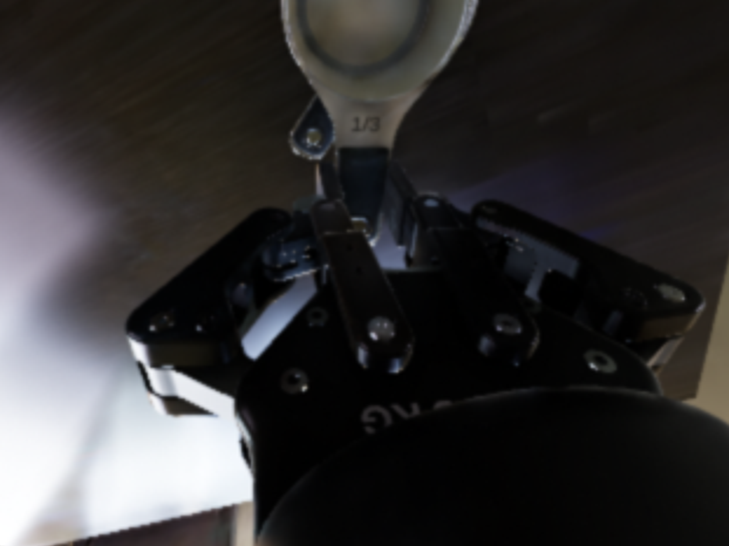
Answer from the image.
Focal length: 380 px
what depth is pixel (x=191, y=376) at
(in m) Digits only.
0.080
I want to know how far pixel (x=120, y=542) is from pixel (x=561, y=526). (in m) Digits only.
1.163
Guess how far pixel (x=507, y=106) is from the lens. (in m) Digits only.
0.287
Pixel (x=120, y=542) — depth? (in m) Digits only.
0.885
